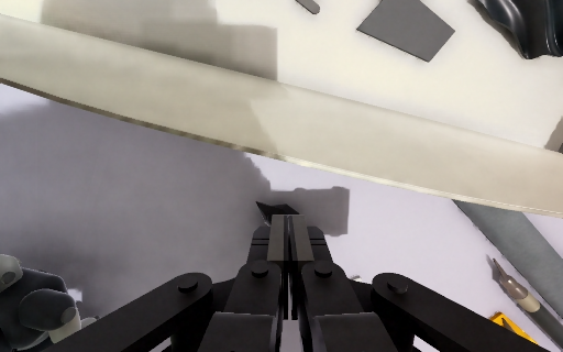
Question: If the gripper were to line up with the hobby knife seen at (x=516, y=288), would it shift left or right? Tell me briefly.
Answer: The hobby knife seen at (x=516, y=288)? right.

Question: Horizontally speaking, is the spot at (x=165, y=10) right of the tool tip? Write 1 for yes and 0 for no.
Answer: 0

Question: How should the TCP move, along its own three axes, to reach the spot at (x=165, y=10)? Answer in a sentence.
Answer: Using the gripper's own axes, the move from the fingertips to the spot at (x=165, y=10) is 51 mm to the left, 93 mm up and 25 mm forward.

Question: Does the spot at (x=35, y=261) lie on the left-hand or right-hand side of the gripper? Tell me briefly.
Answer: Going by the photo, left.

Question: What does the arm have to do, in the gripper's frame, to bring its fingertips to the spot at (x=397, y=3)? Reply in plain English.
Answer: 44 mm to the right, 95 mm up and 22 mm forward from the fingertips.

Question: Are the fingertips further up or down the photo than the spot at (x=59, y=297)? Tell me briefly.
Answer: The fingertips are further up in the photo.

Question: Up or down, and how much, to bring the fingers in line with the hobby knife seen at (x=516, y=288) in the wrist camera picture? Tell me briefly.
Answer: 38 mm down in the tool frame.

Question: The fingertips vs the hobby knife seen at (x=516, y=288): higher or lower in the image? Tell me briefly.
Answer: The fingertips are higher in the image.

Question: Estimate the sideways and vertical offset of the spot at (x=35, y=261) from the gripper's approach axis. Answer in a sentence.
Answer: To line the gripper up with the spot at (x=35, y=261) in its own frame, it should move 135 mm to the left and 26 mm down.

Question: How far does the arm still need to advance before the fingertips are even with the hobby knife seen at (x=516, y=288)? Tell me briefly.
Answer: 19 mm more.

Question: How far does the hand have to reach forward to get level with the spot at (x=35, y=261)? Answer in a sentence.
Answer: I'd say 26 mm.

